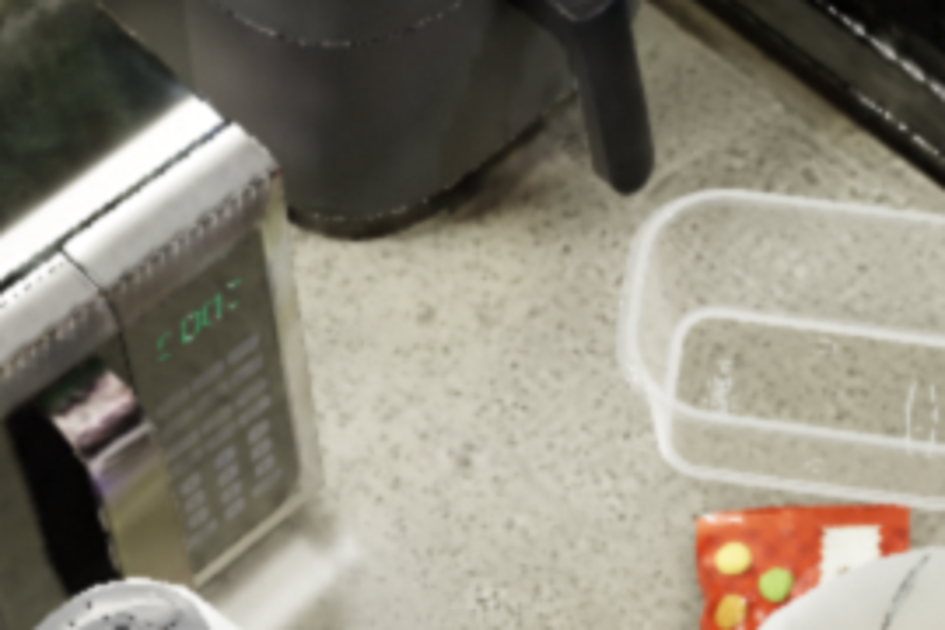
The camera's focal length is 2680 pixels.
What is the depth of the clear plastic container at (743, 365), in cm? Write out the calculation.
Real size ≈ 13.8 cm
Opposite edges: (814, 493), (852, 203)
Size in pixels = √((852 - 814)² + (493 - 203)²) = 292 px
Distance = focal length × real size / size in pixels = 2680 × 13.8 / 292 = 126.7 cm
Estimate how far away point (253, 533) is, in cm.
123.2
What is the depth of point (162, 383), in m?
1.094
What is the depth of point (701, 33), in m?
1.468
